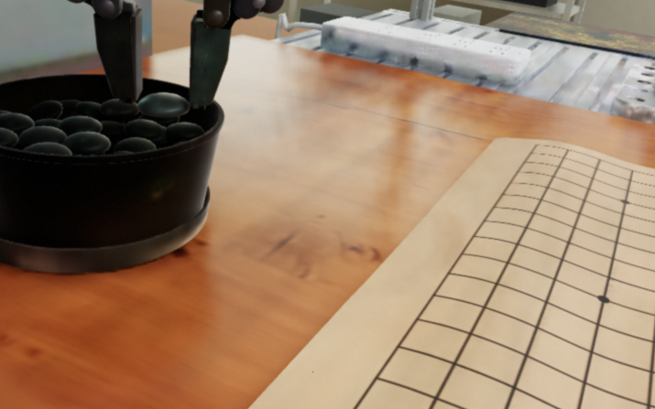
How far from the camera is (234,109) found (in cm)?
53.7

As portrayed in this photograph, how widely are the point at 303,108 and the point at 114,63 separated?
1.018 feet

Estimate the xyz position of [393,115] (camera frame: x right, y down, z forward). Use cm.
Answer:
(5.7, -7.7, 56.6)

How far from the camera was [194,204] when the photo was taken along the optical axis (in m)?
0.33

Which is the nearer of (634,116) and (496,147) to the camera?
(496,147)

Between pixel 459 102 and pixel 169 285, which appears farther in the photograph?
pixel 459 102

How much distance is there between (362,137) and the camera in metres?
0.51

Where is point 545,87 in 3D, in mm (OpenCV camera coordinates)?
(241, -129, 720)

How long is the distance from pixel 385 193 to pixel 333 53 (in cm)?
38.6

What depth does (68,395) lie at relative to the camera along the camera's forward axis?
231 millimetres

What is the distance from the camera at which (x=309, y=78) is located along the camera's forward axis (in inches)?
25.51

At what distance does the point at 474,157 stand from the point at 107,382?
333mm

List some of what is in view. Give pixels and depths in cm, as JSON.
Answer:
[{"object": "white power strip", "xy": [332, 37], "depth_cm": 76.9}, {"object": "round black container", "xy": [140, 249], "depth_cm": 30.5}, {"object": "black go stone", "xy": [156, 106], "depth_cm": 26.1}]

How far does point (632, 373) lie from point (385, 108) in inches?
14.21

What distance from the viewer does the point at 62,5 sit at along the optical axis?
547 mm

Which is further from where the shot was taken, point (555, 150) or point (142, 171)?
point (555, 150)

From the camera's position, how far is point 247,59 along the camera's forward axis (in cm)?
68.8

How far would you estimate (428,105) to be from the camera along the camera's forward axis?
0.60 m
